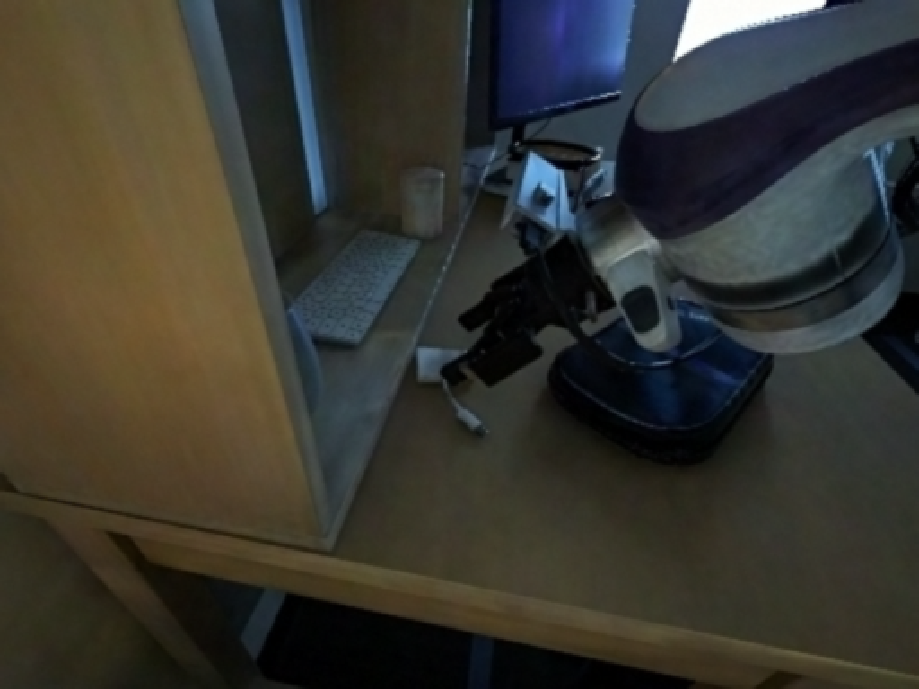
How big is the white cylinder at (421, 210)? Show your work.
True size: about 10.7 cm
Endpoints: (421, 167), (421, 238)
Size in pixels = 238 - 167 = 71 px
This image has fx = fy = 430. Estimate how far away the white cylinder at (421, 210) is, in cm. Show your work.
Distance = focal length * true size / size in pixels = 430 * 10.7 / 71 = 64.8 cm
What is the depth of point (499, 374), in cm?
36.3
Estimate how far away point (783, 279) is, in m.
0.208
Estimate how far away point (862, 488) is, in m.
0.368
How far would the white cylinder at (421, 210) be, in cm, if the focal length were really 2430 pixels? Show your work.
Distance = focal length * true size / size in pixels = 2430 * 10.7 / 71 = 366.2 cm
